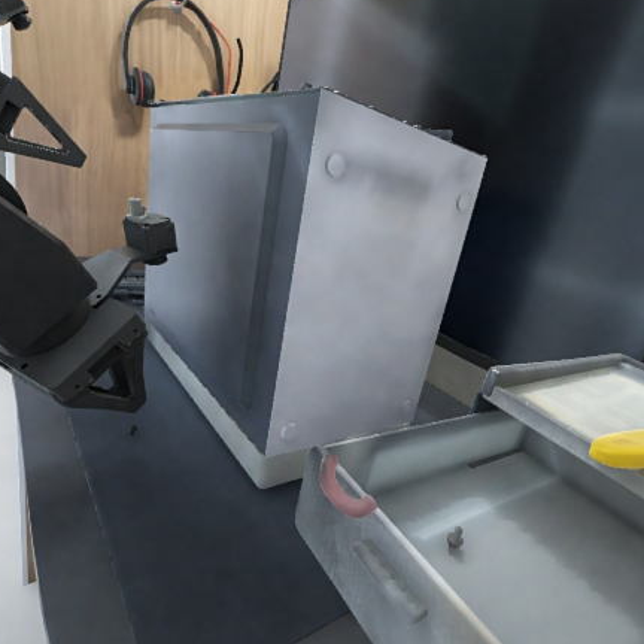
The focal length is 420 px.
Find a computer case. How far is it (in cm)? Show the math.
Position in the image: (258, 182)
Endpoints: (229, 446), (331, 89)
Size in pixels = sqrt((331 - 229)^2 + (446 - 89)^2) = 371 px
Physical size ≈ 28.2 cm
Distance from the camera = focal length * physical size / size in pixels = 420 * 28.2 / 371 = 31.9 cm
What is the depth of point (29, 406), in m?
0.379
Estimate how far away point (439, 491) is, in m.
0.223
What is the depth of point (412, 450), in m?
0.212
